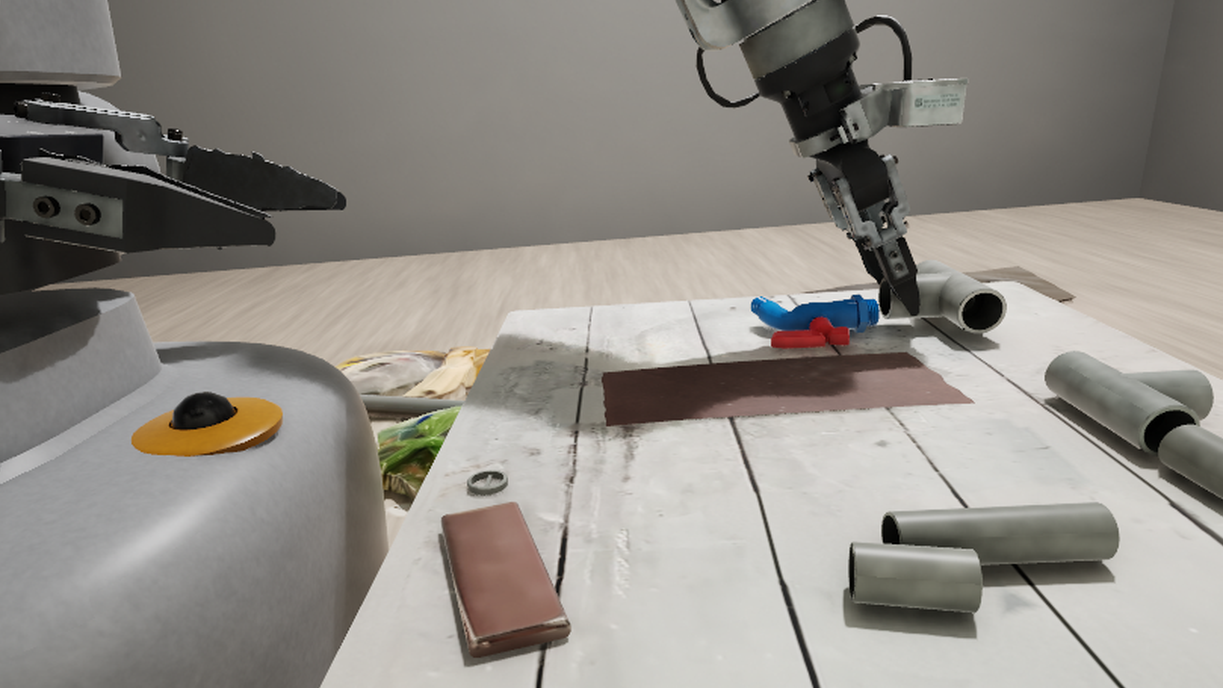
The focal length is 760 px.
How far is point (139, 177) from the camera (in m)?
0.198
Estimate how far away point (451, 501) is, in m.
0.377
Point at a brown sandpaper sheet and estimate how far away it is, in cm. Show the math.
Location: (685, 396)
Edge pixels: (604, 398), (943, 376)
Apparent size = √((943 − 604)² + (398 − 376)²) = 340 px
Physical size ≈ 21.1 cm
Distance from the camera = focal length × physical size / apparent size = 760 × 21.1 / 340 = 47.2 cm
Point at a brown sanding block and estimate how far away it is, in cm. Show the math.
Location: (498, 560)
Edge pixels: (455, 587), (545, 567)
Apparent size = √((545 − 455)² + (587 − 567)²) = 92 px
Physical size ≈ 3.6 cm
Distance from the camera = focal length × physical size / apparent size = 760 × 3.6 / 92 = 29.7 cm
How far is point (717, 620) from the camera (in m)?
0.275
